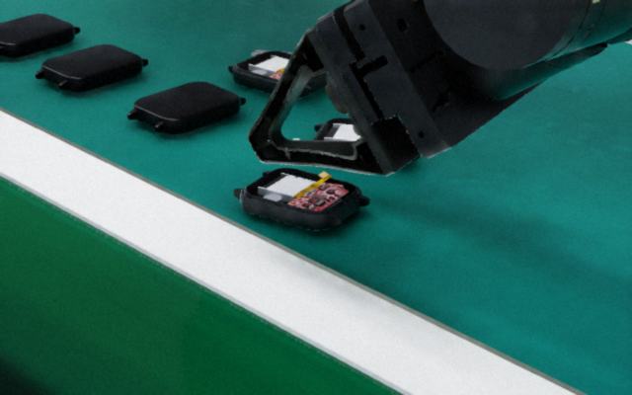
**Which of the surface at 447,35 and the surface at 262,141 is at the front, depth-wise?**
The surface at 447,35 is nearer the lens.

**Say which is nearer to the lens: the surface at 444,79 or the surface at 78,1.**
That would be the surface at 444,79.

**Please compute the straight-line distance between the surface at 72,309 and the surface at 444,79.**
About 17.1 cm.

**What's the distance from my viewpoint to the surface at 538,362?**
That's 59.1 cm.

